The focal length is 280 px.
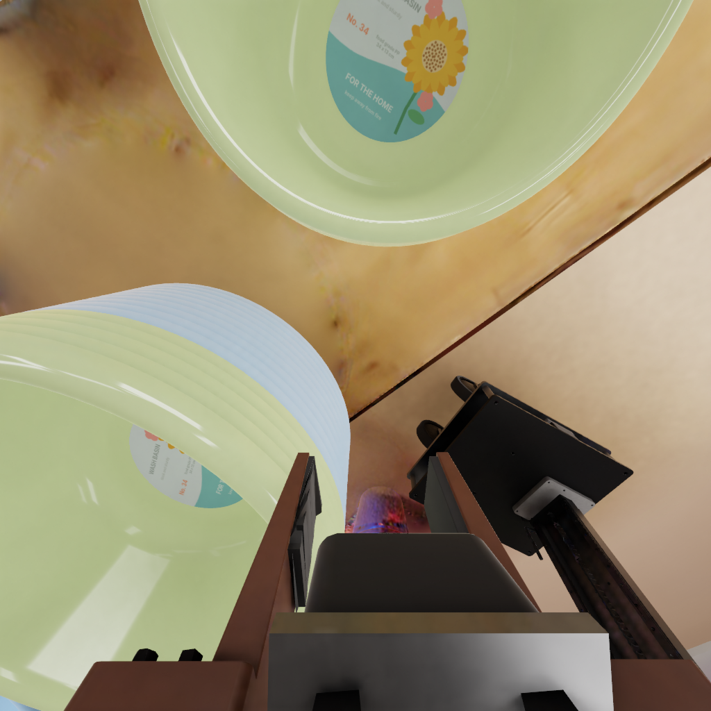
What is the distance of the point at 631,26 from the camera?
176 millimetres

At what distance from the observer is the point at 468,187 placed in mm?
237

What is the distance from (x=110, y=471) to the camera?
1.022ft

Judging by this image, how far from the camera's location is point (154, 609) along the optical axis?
28.7 cm

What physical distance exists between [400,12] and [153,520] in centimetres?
59.4

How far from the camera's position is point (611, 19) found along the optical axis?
19.0cm

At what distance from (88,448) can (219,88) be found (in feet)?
1.181

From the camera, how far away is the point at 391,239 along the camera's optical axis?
21.9 centimetres

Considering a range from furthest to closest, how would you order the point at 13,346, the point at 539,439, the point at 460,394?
the point at 460,394
the point at 539,439
the point at 13,346

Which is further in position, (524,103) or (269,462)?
(524,103)

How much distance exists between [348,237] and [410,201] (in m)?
0.096

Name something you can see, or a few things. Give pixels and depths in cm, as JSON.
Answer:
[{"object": "light blue bowl", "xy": [268, 382], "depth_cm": 19.2}]

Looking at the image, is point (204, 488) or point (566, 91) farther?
point (204, 488)

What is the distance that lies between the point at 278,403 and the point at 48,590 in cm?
31.2

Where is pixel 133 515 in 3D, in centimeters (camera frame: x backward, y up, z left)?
(-32.4, -18.4, 25.6)

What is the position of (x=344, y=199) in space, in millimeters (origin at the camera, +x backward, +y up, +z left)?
(-254, 141, 10)

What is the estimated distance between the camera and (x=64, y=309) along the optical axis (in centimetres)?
17.7

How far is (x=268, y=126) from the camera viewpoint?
0.260 meters
